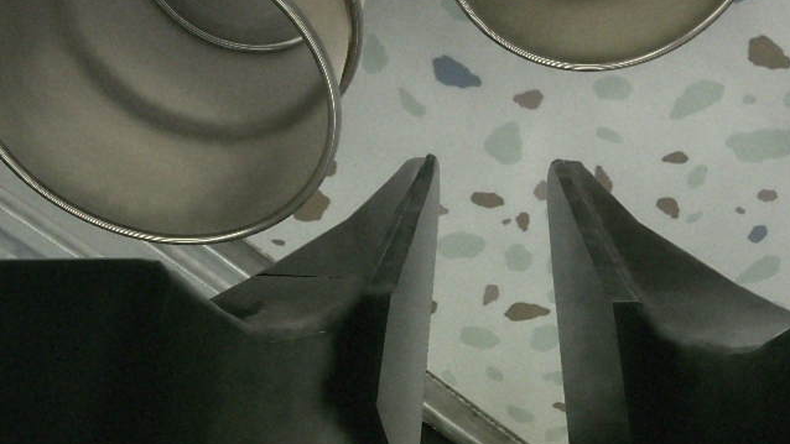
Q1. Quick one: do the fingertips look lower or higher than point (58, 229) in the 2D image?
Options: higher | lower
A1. higher

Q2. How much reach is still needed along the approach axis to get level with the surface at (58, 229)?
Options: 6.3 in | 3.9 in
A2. 3.9 in

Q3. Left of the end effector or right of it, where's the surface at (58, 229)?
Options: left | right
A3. left

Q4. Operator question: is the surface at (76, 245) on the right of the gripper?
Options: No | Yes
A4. No

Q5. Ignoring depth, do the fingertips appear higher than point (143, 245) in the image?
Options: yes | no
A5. yes

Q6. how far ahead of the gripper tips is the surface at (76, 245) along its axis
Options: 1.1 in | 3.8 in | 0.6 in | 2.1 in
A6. 3.8 in

